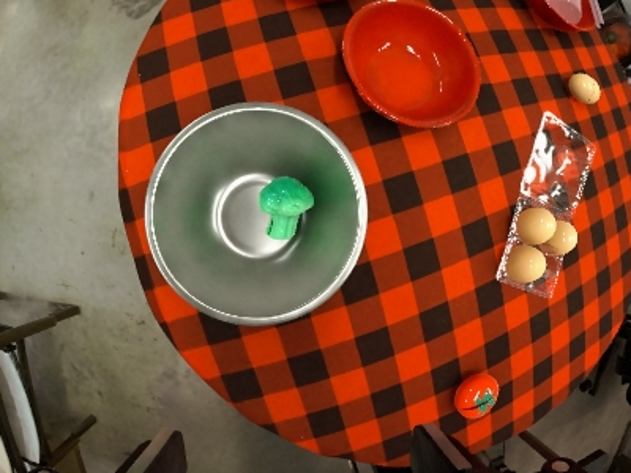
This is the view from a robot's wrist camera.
The off-center distance of point (426, 224) from the gripper centerline is 15 cm to the right.
To center on the egg at (532, 221), the arm must translate right.
With respect to the fingers, the empty red bowl at (414, 79) is located on the right.
With the gripper as reference, the silver basin at (248, 268) sits to the left.
The remaining forward travel before the fingers are even with the silver basin at (248, 268) is 23 cm.
To reach point (363, 196), the hand has to go right.
To line up with point (283, 120), the gripper must shift left.
